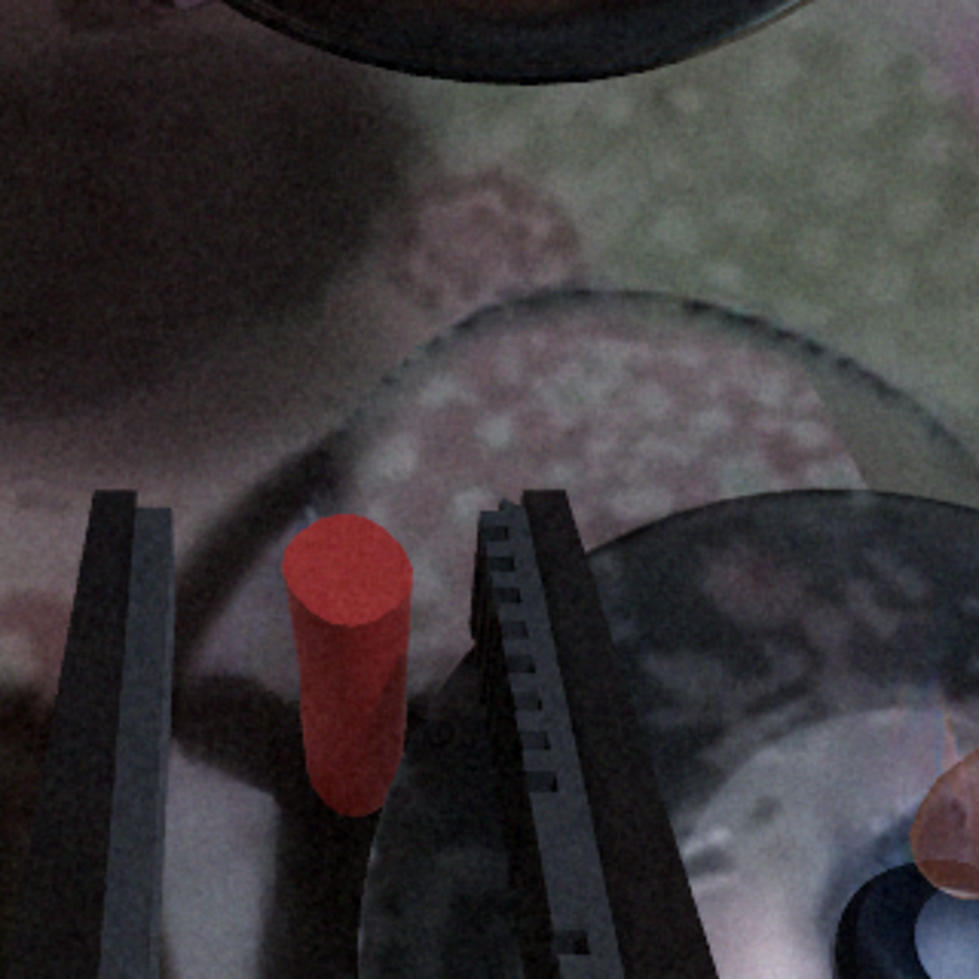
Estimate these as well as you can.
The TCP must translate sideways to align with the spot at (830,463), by 5.9 centimetres right.
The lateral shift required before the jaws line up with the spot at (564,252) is 3.1 centimetres right.
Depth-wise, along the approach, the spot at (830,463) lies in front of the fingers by 4.5 centimetres.
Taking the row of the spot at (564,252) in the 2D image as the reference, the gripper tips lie below it.
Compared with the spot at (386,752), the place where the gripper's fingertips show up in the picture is higher.
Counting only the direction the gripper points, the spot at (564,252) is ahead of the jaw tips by 6.9 centimetres.
